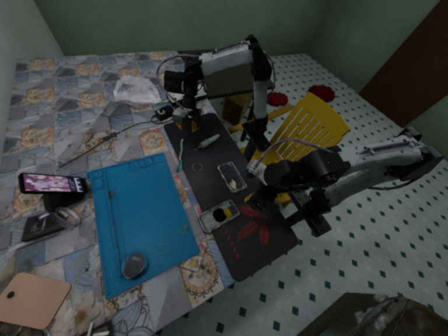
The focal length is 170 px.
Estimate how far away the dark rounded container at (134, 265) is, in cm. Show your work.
Actual size ≈ 6.8 cm
Edges: (127, 257), (140, 274)
Apparent size = √((140 - 127)² + (274 - 257)²) = 21 px
Distance = focal length × actual size / apparent size = 170 × 6.8 / 21 = 55.0 cm
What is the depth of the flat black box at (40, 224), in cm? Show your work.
Actual size ≈ 7.6 cm
Edges: (37, 215), (44, 236)
Apparent size = √((44 - 37)² + (236 - 215)²) = 22 px
Distance = focal length × actual size / apparent size = 170 × 7.6 / 22 = 58.7 cm
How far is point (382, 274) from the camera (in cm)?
138.6
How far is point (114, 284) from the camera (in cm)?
52.5
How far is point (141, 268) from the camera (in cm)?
53.8
